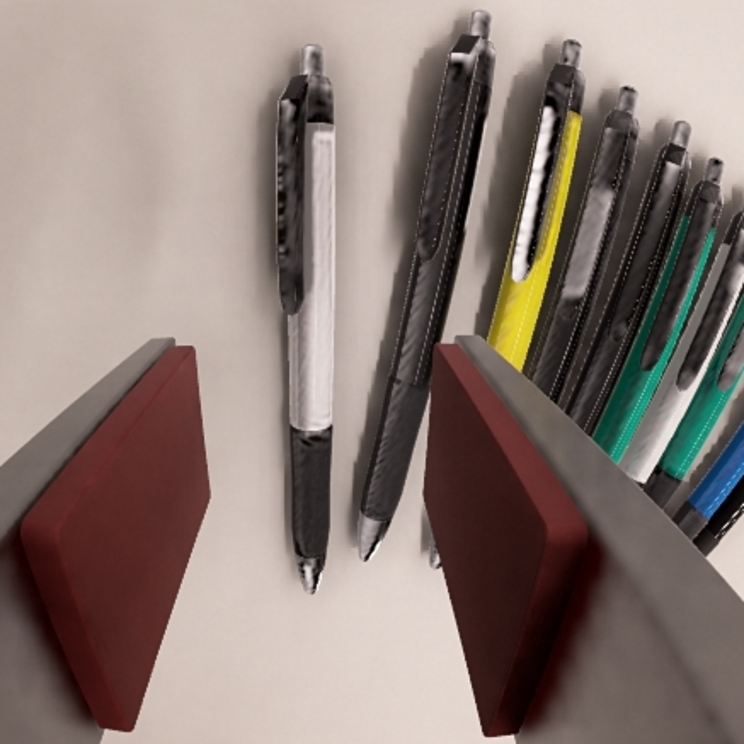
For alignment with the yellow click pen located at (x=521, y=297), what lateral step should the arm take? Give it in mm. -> 46 millimetres to the right
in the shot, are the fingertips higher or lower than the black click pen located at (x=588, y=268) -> Lower
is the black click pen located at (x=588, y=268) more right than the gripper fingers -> Yes
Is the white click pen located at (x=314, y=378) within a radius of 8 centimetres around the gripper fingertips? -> Yes
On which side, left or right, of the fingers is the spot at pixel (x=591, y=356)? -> Right
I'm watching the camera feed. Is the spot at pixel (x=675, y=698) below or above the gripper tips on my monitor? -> Below
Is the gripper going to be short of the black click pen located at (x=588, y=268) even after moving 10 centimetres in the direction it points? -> No
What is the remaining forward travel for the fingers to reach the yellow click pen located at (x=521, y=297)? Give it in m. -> 0.05 metres
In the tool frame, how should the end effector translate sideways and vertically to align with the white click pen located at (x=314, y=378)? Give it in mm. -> 1 millimetre to the left and 12 millimetres down
